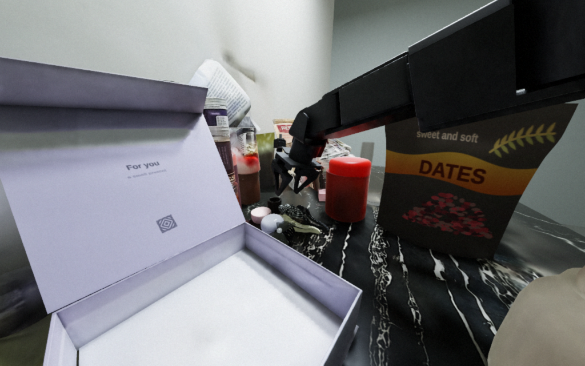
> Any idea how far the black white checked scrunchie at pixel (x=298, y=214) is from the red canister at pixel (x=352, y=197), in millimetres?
133 mm.
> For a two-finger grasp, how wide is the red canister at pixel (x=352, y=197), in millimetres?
101 mm.
